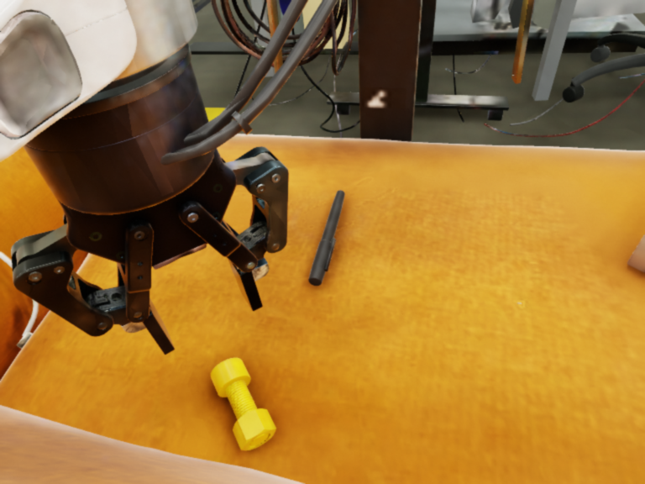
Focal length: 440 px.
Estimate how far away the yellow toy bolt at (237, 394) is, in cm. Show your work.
True size ~ 4.6 cm
Opposite edges: (222, 361), (246, 413)
Size in pixels = sqrt((246 - 222)**2 + (413 - 361)**2) = 57 px
Distance from the camera = focal length * true size / size in pixels = 440 * 4.6 / 57 = 35.5 cm
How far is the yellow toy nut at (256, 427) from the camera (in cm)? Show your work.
True size ~ 2.9 cm
Opposite edges: (235, 437), (272, 420)
Size in pixels = sqrt((272 - 235)**2 + (437 - 420)**2) = 41 px
Distance from the camera = focal length * true size / size in pixels = 440 * 2.9 / 41 = 31.1 cm
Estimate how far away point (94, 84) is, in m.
0.130
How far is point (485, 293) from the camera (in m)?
0.407
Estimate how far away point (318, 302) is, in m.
0.419
